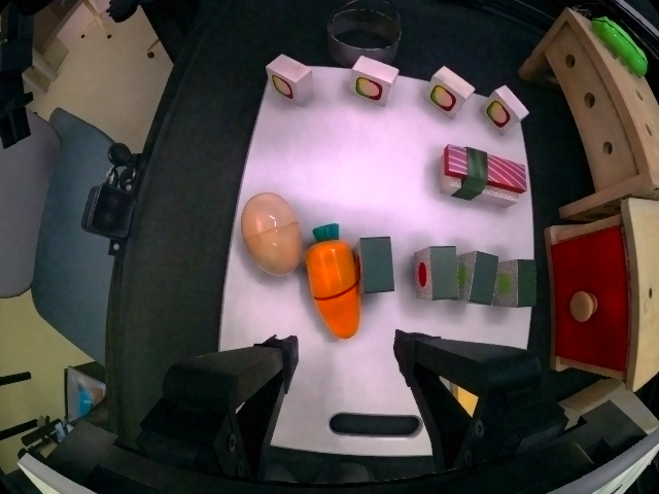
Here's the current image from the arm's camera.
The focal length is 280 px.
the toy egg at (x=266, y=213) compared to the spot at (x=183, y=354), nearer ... the toy egg at (x=266, y=213)
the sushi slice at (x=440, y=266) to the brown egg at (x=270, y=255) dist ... 11.4cm
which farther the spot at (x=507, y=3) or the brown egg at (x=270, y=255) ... the spot at (x=507, y=3)
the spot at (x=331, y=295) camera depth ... 17.9cm
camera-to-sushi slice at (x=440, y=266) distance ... 17.7cm
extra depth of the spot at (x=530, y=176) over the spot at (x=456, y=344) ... 14.6cm
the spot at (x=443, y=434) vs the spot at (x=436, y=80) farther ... the spot at (x=436, y=80)
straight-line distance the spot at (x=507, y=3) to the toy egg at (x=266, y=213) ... 51.1cm
